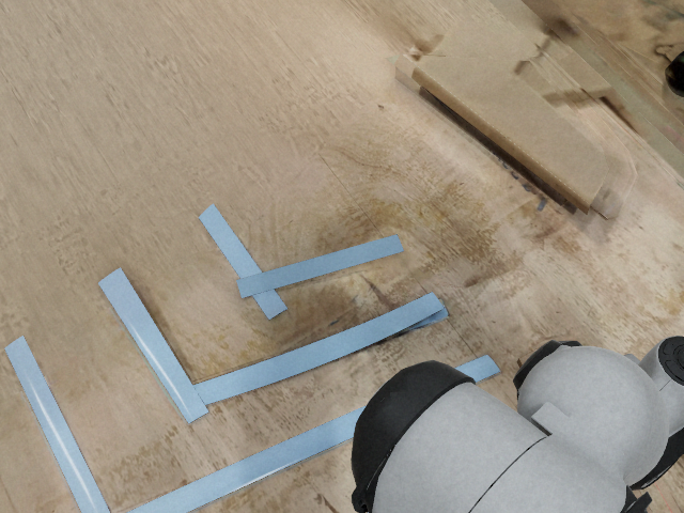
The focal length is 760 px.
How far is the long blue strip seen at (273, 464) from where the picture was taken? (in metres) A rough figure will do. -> 1.1m
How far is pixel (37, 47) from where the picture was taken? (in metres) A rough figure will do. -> 1.5m
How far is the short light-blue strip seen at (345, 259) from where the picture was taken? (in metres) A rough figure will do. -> 1.3m
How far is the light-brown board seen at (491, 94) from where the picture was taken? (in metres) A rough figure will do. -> 1.4m
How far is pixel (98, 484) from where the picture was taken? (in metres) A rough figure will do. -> 1.1m
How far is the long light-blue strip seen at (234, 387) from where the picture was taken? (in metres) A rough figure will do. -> 1.2m
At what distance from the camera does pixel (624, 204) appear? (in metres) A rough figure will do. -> 1.3m
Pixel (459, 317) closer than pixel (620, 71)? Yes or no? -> Yes
